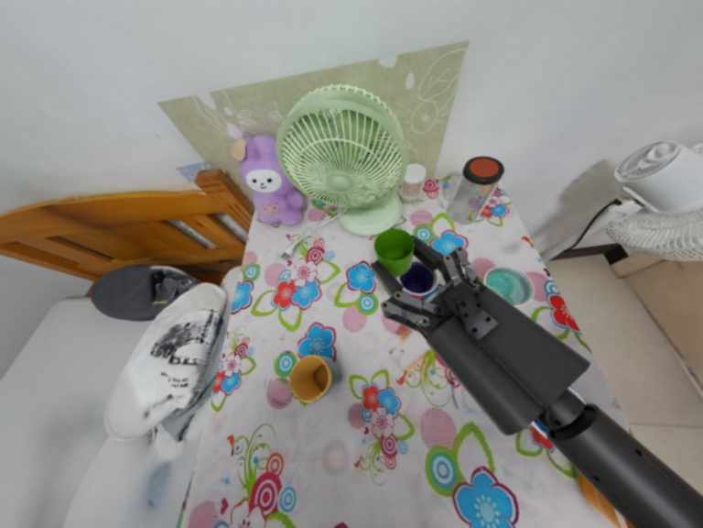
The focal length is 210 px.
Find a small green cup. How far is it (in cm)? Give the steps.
Position in the image: (402, 246)
Endpoints: (380, 233), (411, 264)
Span in pixels = sqrt((411 - 380)^2 + (264 - 233)^2) = 44 px
Actual span: about 6.0 cm
Depth = focal length * actual span / span in pixels = 210 * 6.0 / 44 = 28.6 cm
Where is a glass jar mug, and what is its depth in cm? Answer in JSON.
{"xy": [465, 195], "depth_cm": 44.8}
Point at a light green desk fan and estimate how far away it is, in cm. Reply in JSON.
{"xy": [371, 208], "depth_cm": 56.2}
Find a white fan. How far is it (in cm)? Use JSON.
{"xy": [649, 176], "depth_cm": 44.7}
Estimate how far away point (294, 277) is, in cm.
52.8
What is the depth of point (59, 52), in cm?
35.6
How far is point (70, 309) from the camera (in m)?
0.845
